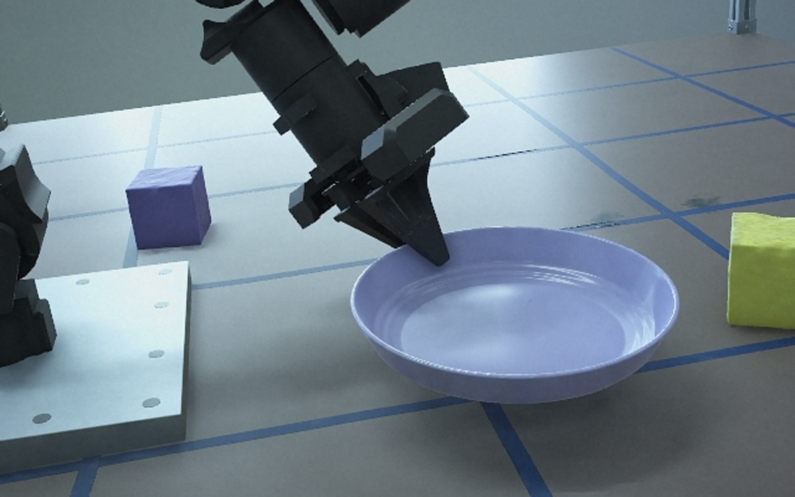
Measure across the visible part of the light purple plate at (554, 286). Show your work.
Actual size ≈ 19.3 cm
Edge pixels: (352, 314), (677, 314)
Size in pixels = 677 − 352 = 325 px
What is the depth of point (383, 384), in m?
0.63
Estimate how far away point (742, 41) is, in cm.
150.6
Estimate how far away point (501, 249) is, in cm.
67.5
